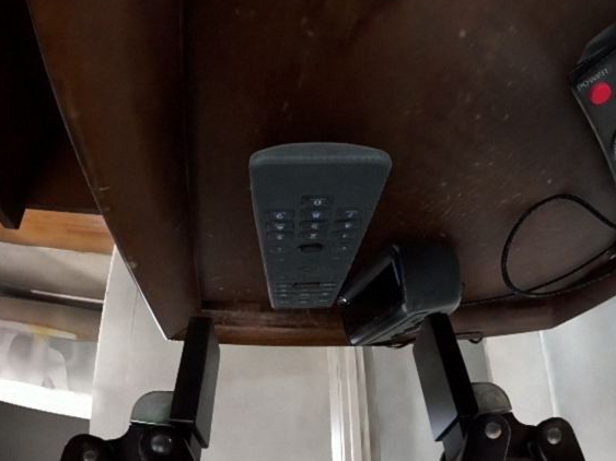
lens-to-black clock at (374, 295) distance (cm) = 23
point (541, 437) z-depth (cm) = 8
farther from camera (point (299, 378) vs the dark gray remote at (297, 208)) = point (299, 378)
